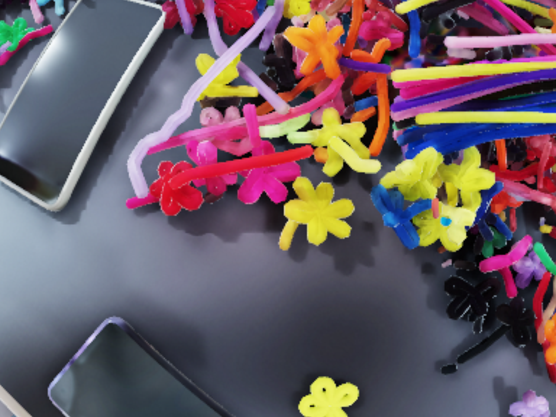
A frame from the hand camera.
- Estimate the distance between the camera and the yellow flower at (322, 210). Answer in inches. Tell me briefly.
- Its depth is about 8.2 inches.
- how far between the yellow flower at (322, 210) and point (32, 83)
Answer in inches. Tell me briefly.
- 8.8 inches
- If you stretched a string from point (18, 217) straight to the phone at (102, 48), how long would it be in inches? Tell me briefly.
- About 5.3 inches apart.
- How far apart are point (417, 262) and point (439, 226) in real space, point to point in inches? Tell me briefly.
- Just about 1.2 inches.
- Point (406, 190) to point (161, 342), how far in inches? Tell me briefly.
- Roughly 6.8 inches in a straight line.
